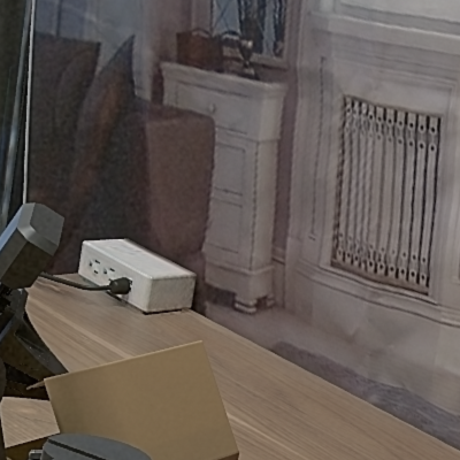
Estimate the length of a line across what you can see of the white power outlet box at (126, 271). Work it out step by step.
Actual size ≈ 15.7 cm
Edges: (81, 248), (191, 305)
Size in the image = √((191 − 81)² + (305 − 248)²) = 124 px
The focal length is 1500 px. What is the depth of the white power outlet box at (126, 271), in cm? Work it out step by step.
Distance = focal length × actual size / size in the image = 1500 × 15.7 / 124 = 189.9 cm
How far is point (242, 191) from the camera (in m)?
1.733
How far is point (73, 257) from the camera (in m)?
1.970
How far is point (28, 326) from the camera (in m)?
0.998
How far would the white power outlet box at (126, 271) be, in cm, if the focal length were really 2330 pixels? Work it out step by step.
Distance = focal length × actual size / size in the image = 2330 × 15.7 / 124 = 295.0 cm
